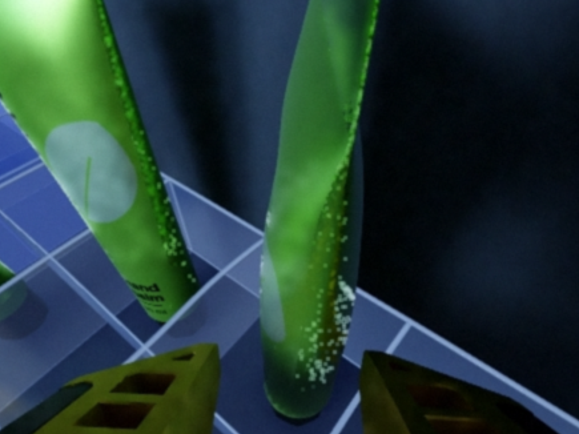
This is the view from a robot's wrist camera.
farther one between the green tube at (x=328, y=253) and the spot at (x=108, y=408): spot at (x=108, y=408)
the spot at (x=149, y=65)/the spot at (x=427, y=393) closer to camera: spot at (x=427, y=393)
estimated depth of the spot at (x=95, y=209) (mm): 96
